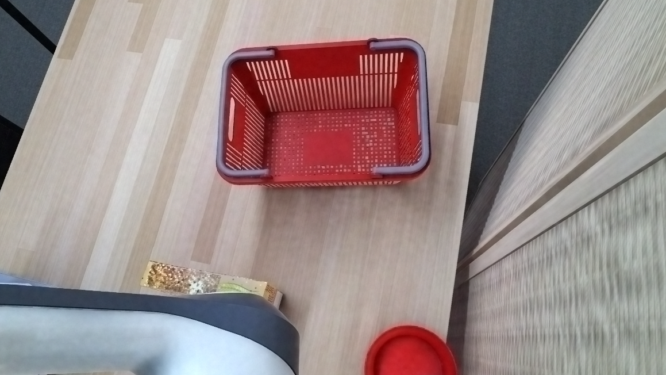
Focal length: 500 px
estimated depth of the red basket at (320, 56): 70.1 centimetres
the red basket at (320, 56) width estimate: 27.7 centimetres
